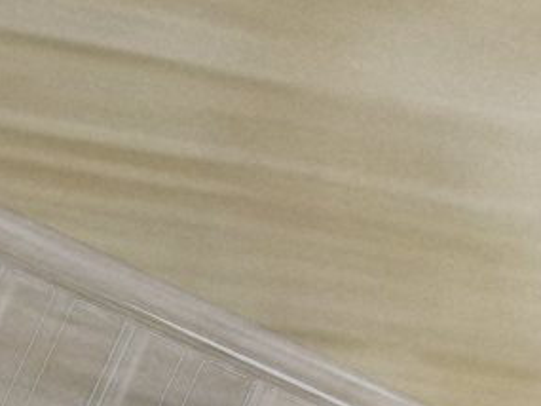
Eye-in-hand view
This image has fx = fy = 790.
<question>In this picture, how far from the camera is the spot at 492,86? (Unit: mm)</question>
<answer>297 mm</answer>
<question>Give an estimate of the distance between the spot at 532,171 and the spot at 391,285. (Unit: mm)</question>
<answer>69 mm</answer>
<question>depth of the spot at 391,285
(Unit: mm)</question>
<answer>297 mm</answer>
